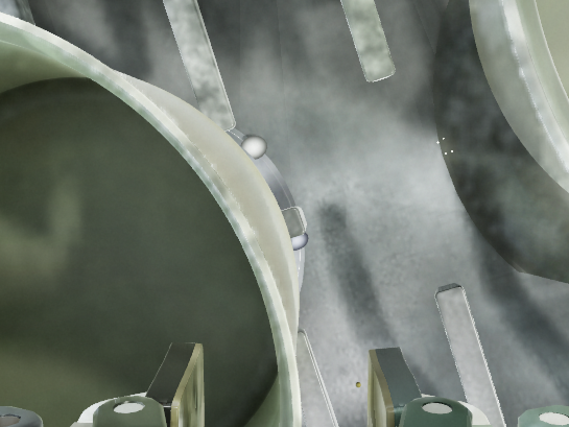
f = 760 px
Point (37,397) appears at a camera distance of 28cm.
From where the picture was taken, point (111,352) is about 27cm away.
The vector from point (554,350) to point (105,298) has a length of 18cm.
Of point (554,350) and point (289,318), the one sitting further away is point (554,350).
Along the camera's viewing axis, point (347,299) is 33cm out.
In the real scene, point (111,352) and point (347,299) are separated by 11cm, point to point.
Point (231,351) appears at a camera distance of 27cm.
Measured from the camera, point (105,298) is 27cm away.
